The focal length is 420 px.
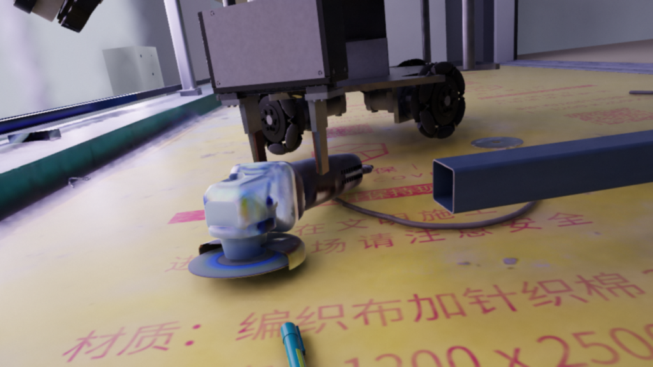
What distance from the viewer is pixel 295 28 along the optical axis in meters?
0.388

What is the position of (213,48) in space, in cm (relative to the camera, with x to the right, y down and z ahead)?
(-11.7, -13.9, 43.4)

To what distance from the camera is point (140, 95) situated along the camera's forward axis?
61.70 inches

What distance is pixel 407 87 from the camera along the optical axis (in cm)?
77.9

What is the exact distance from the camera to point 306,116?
794mm

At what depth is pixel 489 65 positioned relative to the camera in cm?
75.3

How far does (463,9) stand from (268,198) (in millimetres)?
488

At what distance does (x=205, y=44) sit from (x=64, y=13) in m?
0.265

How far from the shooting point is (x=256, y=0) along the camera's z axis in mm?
396

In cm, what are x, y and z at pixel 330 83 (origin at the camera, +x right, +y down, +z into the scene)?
(0.4, -9.5, 39.9)

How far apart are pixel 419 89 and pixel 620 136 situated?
43.6 centimetres

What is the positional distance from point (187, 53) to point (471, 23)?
1541 millimetres

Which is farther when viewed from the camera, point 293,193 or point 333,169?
point 333,169

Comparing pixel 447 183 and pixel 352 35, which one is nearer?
pixel 447 183

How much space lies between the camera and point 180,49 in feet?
6.200

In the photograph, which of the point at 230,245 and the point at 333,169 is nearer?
the point at 230,245

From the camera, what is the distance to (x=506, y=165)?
0.853 feet
